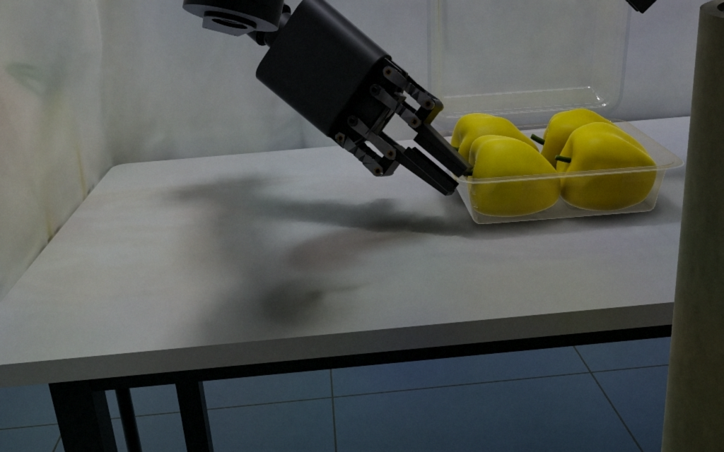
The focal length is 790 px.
Input: Is the spot at (405, 402) nearer than 0.8 metres to the camera or not? True or false?
Output: False.
Input: What is the depth value of the spot at (607, 163)? Answer in metres. Use a full sentence.
Output: The camera sees the spot at (607, 163) at a depth of 0.69 metres.
Input: Say which is more distant from the camera: the spot at (698, 223) or the spot at (471, 414). Use a full sentence.
Output: Given the spot at (698, 223) and the spot at (471, 414), the farther one from the lens is the spot at (471, 414).
Input: Find the distance between the spot at (405, 402) and the spot at (698, 223). Answer in metres. Use a full sentence.
Output: As the crow flies, the spot at (405, 402) to the spot at (698, 223) is 1.47 metres.
